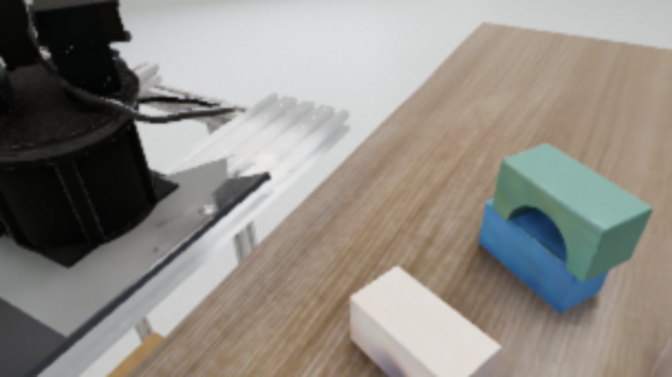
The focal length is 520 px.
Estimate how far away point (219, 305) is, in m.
0.26
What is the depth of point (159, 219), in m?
0.32
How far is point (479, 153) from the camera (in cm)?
36.5
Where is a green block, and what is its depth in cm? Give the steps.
Location: (591, 201)
Opposite edges: (499, 172), (632, 253)
Size in the image = √((632 − 499)² + (253 − 172)²) = 156 px
Actual size ≈ 6.8 cm
Depth = focal length × actual size / size in the image = 520 × 6.8 / 156 = 22.7 cm
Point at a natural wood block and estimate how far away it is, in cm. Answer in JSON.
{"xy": [446, 373], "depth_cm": 19.4}
